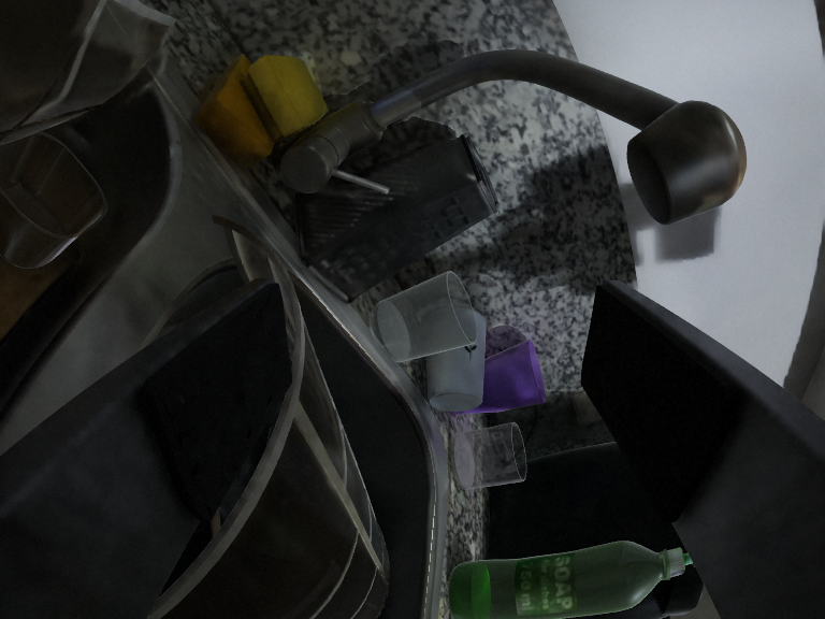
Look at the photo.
Prompt: open gripper how much for the clear glass at (400, 318)?
Response: Approx. 7.4 cm

